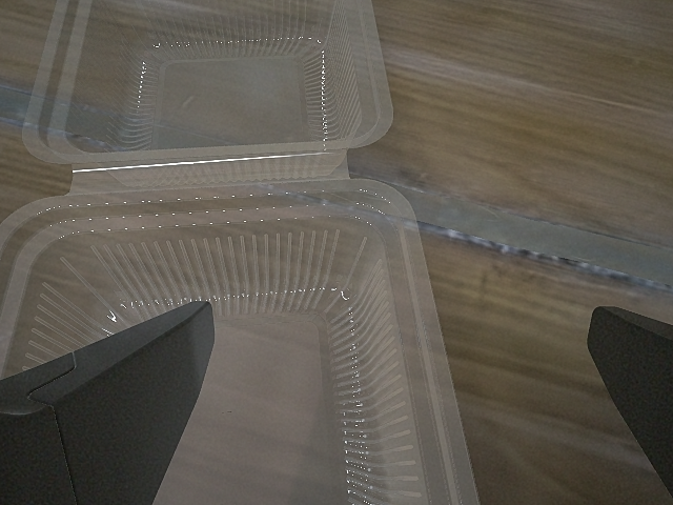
(1) Tell me the distance from the viewpoint to pixel (594, 185).
Solution: 22.1 cm or so.
(2) Figure out whether pixel (451, 45) or pixel (497, 334) is nearer the camera.
Solution: Pixel (497, 334) is in front.
(3) Pixel (13, 28) from pixel (451, 45), distance?
Solution: 24.1 cm or so.
